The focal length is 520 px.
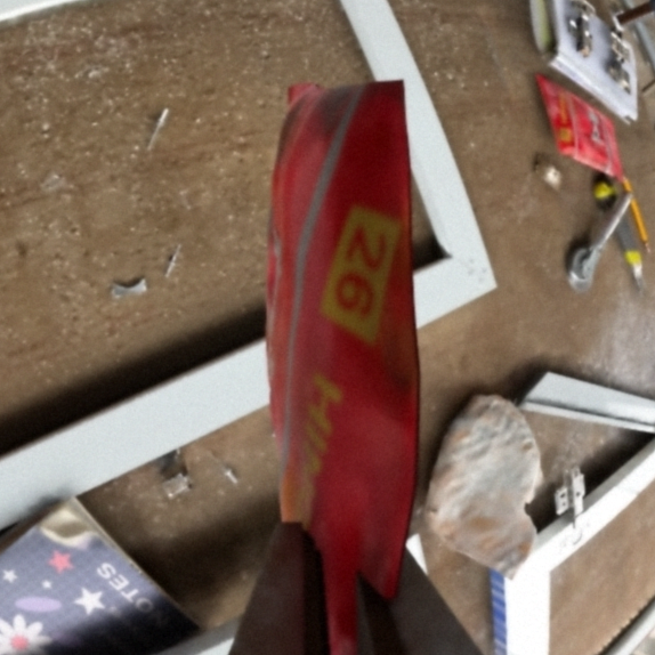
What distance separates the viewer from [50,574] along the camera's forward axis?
0.304m

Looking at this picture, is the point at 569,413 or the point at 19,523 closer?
the point at 19,523

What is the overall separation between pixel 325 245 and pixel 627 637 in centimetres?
97.2

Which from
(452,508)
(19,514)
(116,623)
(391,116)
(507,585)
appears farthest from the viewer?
(507,585)

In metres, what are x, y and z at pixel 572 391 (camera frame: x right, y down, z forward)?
(0.290, 0.075, 0.568)

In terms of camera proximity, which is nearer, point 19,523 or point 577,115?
point 19,523

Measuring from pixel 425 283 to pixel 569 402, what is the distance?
0.258 m

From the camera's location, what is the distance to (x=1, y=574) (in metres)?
0.285

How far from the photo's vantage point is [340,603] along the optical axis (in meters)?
0.072

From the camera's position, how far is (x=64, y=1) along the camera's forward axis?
0.322 meters

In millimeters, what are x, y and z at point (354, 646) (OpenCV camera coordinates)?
(4, 46, 65)

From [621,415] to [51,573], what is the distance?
0.676 meters

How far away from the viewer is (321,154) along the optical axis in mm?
82

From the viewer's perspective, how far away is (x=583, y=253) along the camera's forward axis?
59.1 centimetres

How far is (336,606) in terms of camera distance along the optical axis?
2.87 inches

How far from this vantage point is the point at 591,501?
0.573 metres

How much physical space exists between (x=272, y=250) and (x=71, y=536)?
28.9cm
